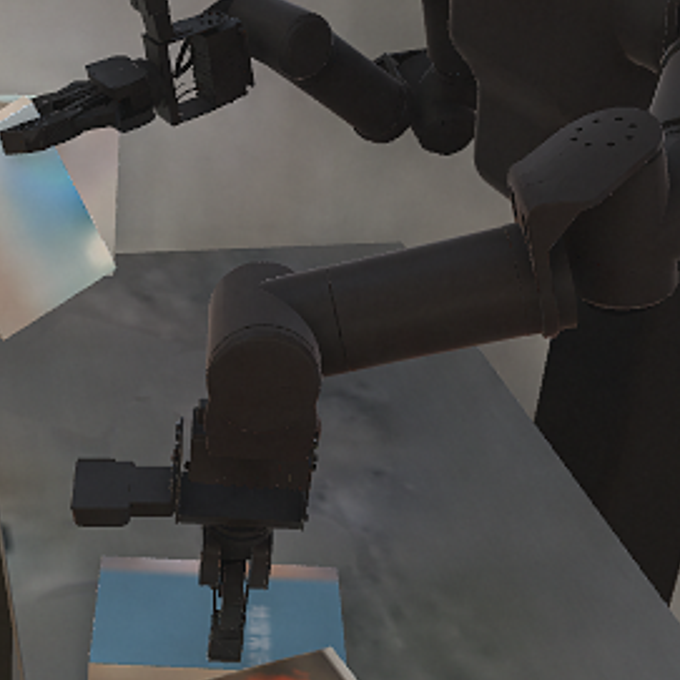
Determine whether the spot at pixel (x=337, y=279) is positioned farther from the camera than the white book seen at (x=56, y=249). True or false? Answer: false
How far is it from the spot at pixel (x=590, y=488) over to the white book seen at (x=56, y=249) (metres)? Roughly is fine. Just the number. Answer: 0.7
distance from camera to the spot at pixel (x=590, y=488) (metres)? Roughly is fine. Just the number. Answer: 1.8
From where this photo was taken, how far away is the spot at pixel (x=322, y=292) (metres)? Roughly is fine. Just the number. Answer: 1.0
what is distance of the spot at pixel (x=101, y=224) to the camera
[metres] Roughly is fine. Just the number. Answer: 1.9
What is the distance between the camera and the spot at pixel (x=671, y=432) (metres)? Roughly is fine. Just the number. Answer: 1.7
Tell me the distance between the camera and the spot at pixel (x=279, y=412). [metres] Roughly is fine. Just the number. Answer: 1.0
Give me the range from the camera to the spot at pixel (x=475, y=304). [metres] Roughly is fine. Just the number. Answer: 1.0
